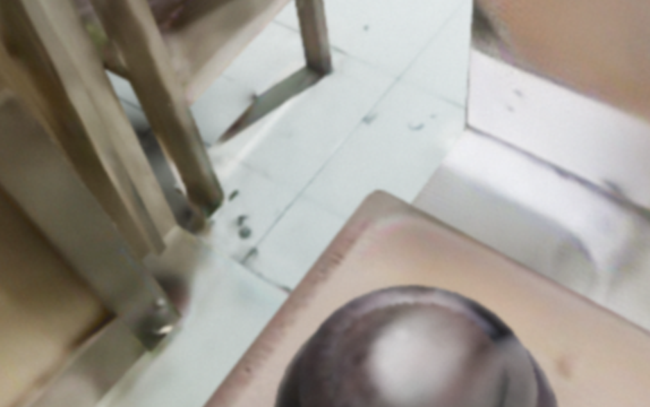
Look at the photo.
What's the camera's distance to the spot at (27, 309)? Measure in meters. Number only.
1.163
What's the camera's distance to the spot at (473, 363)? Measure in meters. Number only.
0.123
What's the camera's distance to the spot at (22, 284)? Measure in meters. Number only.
1.134
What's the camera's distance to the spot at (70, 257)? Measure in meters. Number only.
1.147
